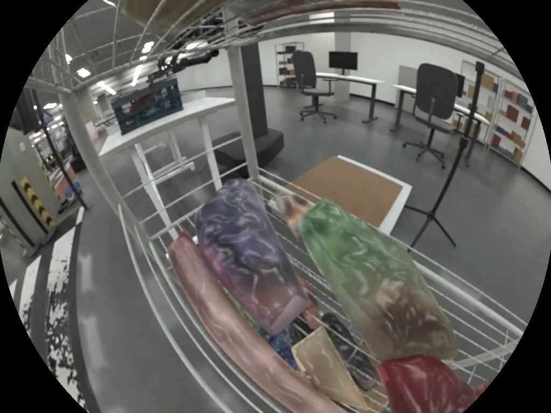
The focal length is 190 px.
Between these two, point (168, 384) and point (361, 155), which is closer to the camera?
point (168, 384)

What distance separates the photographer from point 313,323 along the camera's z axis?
352mm

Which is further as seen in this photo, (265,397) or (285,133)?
(285,133)

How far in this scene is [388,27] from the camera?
0.091 m

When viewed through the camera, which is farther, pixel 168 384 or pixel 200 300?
pixel 168 384

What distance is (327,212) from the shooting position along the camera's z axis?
227 millimetres

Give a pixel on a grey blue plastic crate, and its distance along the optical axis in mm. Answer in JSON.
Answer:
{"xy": [172, 98], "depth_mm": 648}

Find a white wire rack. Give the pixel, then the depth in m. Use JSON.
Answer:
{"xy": [237, 68], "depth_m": 0.247}

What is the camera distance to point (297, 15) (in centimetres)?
9.4

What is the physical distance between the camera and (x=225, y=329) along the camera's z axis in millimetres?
140

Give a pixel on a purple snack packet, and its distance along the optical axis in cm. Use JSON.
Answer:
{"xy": [263, 270], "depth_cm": 17.6}

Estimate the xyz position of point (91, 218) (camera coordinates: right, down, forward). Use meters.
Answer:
(-1.955, 0.129, 1.377)

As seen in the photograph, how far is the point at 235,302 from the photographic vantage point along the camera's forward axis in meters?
0.404

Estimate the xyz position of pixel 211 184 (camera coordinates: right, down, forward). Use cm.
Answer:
(-55.0, -18.8, 159.0)

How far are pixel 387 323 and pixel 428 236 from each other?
126.9 cm

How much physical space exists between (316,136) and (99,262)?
8.536ft

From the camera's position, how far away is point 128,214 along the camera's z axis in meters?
0.228

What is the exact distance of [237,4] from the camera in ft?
0.359

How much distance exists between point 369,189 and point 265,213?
121.4 centimetres

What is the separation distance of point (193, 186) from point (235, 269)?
1595 mm
